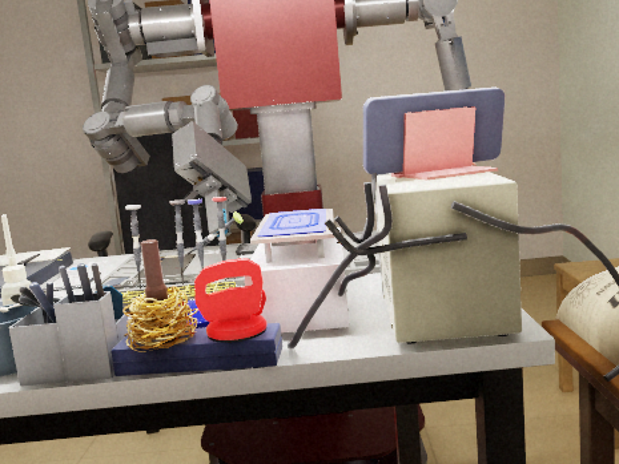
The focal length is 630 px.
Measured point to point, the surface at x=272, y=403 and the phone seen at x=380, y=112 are 31.4 centimeters apart.
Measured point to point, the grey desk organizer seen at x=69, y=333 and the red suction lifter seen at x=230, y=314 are 14.6 centimeters apart.
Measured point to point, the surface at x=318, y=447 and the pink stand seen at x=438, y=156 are 87.7 centimeters apart.
